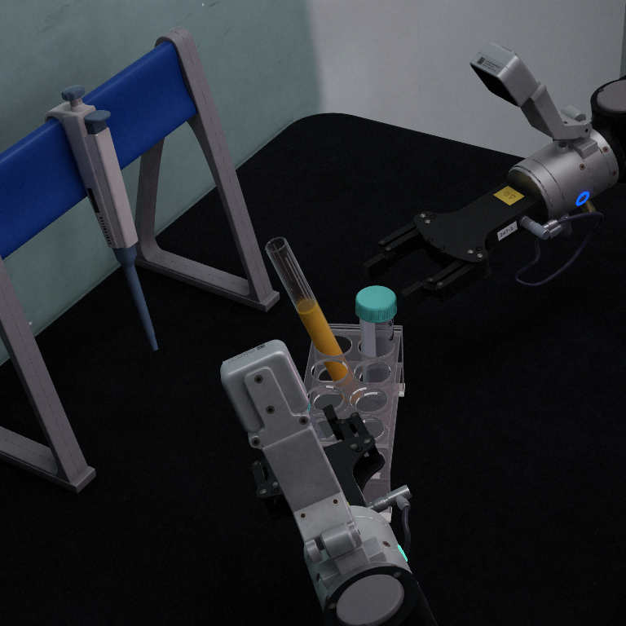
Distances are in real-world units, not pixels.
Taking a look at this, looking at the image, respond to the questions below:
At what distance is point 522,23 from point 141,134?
3.569 ft

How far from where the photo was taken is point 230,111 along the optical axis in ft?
5.034

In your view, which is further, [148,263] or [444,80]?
[444,80]

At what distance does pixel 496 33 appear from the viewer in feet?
6.827

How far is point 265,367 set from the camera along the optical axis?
2.690 ft

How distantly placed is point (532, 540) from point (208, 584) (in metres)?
0.253

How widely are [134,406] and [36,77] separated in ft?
0.991

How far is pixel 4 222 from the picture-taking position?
1099 millimetres

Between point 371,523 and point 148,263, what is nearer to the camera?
point 371,523

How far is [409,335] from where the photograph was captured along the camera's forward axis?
4.332 ft

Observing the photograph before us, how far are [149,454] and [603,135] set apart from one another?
1.544ft

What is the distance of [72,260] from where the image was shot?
1.374 meters

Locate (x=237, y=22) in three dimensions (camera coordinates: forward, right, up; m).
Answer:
(1.497, -0.079, 0.305)

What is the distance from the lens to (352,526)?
2.753ft

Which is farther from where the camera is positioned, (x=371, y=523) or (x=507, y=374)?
(x=507, y=374)

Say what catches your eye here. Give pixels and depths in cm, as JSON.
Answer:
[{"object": "large centrifuge tube", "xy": [376, 340], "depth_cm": 117.6}, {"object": "test tube", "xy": [306, 297], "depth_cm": 115.8}]

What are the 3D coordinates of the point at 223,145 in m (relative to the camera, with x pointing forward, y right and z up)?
(1.292, -0.081, 0.152)

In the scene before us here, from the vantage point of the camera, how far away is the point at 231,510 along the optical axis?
1.154m
